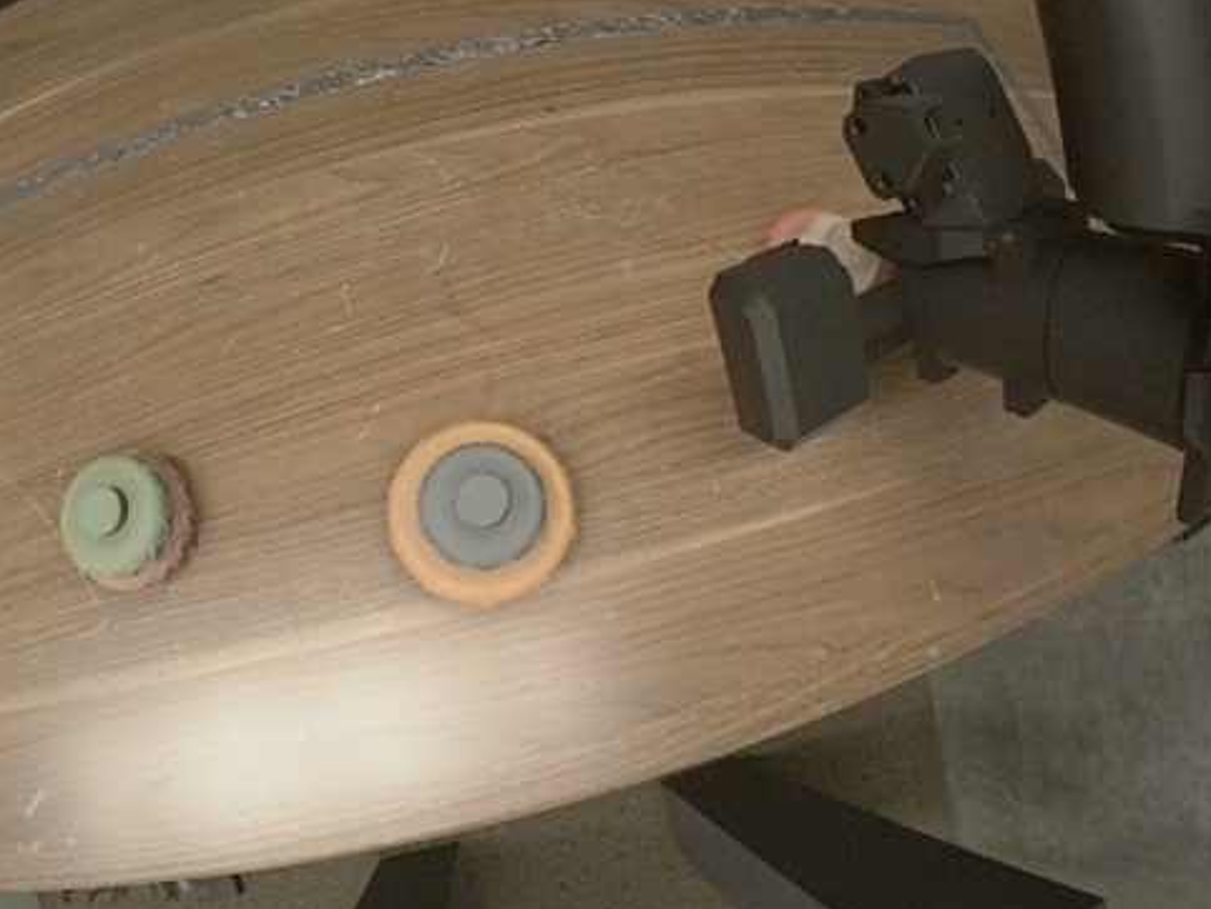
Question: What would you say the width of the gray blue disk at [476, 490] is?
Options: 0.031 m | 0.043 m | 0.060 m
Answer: 0.060 m

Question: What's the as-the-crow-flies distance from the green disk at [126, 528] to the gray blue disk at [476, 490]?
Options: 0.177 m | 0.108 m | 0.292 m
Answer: 0.177 m

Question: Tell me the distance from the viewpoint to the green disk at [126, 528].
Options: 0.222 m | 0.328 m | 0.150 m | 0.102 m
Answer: 0.328 m

